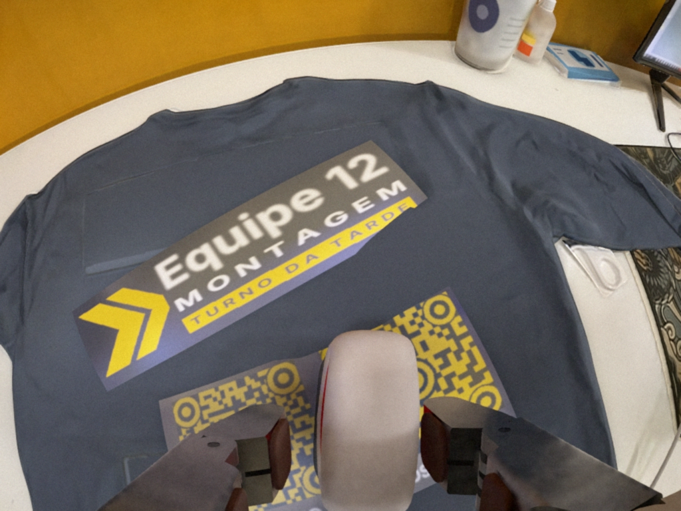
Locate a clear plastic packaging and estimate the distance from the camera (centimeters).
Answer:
(599, 269), 25.0 centimeters

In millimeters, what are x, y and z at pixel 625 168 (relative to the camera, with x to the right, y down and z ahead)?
(345, -106, 295)

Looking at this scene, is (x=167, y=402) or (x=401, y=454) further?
(x=167, y=402)

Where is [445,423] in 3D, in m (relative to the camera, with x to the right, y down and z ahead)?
(0.044, 0.070, 0.123)

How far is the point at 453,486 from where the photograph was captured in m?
0.113

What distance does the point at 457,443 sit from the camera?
116mm

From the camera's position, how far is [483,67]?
0.363 meters

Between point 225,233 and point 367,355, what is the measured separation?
0.543 ft

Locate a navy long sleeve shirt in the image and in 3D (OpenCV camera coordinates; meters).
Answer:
[505,269], at (0.130, 0.011, 0.243)

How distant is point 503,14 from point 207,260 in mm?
403

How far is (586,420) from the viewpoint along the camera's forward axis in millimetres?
191

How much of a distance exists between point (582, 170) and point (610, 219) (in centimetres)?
6.3

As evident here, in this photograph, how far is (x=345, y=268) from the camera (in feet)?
0.805

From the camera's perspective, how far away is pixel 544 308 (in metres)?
0.229

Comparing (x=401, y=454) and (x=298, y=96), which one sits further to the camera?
(x=298, y=96)

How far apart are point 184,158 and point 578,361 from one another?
0.392 m

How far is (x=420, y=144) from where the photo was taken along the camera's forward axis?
11.63 inches

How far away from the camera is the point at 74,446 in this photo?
7.14 inches

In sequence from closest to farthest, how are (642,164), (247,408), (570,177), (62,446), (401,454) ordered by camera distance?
(401,454) < (247,408) < (62,446) < (570,177) < (642,164)
